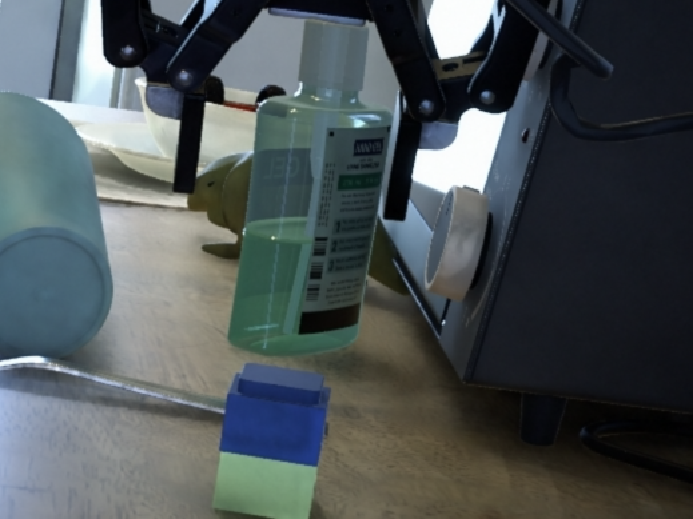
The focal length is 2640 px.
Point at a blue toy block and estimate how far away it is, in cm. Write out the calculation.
Position in the image: (281, 410)
Endpoints: (225, 404), (325, 421)
Size in the image = √((325 - 225)² + (421 - 404)²) = 101 px
Real size ≈ 3.2 cm
Distance from the camera = focal length · real size / size in the image = 2640 · 3.2 / 101 = 83.6 cm
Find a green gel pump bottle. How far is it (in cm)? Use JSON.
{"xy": [330, 234], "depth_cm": 109.1}
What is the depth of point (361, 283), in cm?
112.1
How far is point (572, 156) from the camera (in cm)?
97.6
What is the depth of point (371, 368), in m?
1.092
